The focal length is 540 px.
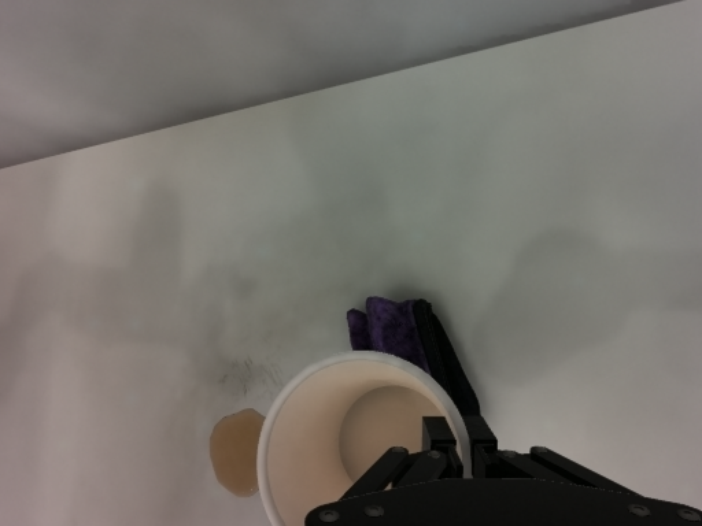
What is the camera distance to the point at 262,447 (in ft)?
0.602

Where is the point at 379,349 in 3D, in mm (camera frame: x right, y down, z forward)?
(20, 61, 377)

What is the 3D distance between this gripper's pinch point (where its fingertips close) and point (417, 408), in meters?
0.058

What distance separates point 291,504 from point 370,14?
35.0cm

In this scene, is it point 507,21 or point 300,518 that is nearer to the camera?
point 300,518

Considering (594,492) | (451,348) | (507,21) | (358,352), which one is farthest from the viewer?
(507,21)

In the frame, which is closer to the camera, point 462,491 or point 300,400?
point 462,491

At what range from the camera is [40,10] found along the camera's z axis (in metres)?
0.423

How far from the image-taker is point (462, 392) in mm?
357

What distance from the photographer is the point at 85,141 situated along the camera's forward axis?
0.686 m

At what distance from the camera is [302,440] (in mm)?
212

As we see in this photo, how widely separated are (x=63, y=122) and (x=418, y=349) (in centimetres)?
51.4

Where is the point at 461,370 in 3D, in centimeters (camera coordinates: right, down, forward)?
(7.4, 7.2, 36.2)

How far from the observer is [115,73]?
51.3 cm

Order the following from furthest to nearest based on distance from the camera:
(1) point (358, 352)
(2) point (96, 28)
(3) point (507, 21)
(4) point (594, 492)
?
(2) point (96, 28), (3) point (507, 21), (1) point (358, 352), (4) point (594, 492)

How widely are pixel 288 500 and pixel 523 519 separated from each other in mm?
96

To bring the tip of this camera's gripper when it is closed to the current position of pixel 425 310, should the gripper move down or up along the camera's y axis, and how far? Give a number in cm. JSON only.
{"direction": "up", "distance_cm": 2.8}

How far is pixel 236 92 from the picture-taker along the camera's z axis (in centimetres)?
53.8

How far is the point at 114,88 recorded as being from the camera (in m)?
0.542

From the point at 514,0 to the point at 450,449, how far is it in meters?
0.339

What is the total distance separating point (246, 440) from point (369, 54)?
0.343 metres

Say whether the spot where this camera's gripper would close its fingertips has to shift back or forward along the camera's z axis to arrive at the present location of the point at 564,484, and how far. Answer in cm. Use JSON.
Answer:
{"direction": "back", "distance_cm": 5.5}

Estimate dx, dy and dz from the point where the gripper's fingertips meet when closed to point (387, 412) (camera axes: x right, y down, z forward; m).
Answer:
(-0.018, 0.008, 0.060)

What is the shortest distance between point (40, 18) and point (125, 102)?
14.0 centimetres

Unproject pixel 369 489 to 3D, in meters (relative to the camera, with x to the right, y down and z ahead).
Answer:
(0.005, 0.057, 0.137)

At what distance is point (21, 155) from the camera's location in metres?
0.747

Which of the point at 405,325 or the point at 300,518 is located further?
the point at 405,325
